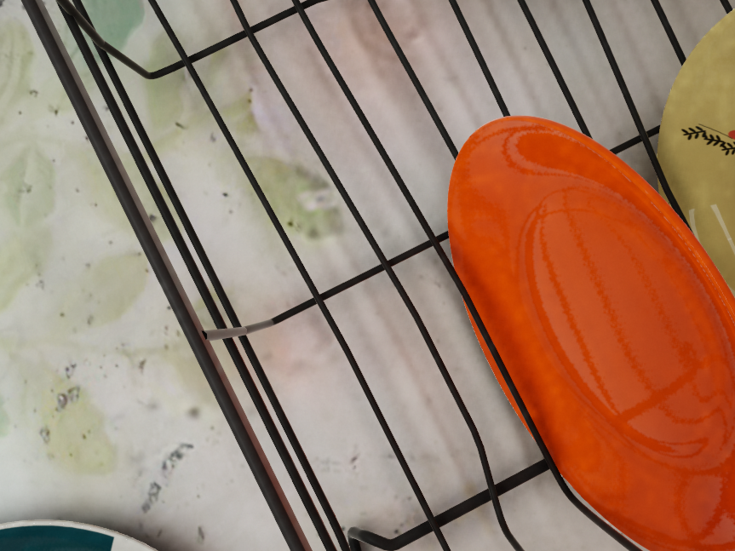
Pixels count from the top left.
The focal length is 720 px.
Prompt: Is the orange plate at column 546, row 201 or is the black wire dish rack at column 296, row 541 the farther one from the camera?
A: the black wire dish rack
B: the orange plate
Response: B

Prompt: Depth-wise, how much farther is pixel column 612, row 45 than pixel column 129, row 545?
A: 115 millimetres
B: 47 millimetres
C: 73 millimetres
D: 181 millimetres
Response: B

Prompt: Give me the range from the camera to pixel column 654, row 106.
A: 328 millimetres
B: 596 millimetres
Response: A

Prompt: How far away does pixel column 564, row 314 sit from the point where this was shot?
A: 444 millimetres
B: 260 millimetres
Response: B

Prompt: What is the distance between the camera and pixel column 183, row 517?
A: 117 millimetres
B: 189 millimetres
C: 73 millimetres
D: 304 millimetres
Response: D

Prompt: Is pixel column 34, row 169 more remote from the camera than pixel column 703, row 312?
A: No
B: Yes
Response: B

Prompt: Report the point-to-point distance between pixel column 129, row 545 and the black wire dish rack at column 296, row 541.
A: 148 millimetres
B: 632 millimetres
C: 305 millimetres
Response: A

